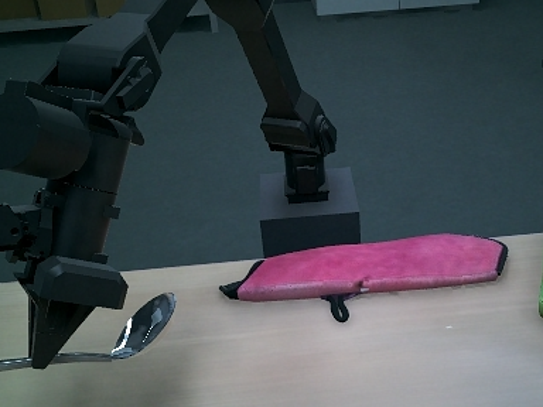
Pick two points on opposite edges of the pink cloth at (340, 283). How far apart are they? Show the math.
Actual size ≈ 33.3 cm
Opposite edges: (226, 296), (504, 265)
Size in the image = √((504 - 226)² + (296 - 265)²) = 280 px
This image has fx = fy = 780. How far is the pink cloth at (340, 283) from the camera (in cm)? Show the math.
Distance = focal length × actual size / size in the image = 780 × 33.3 / 280 = 92.8 cm
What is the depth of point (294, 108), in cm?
101.2
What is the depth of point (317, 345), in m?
0.842
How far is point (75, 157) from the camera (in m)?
0.597
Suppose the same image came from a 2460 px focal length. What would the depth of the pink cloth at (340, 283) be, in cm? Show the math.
Distance = focal length × actual size / size in the image = 2460 × 33.3 / 280 = 292.6 cm
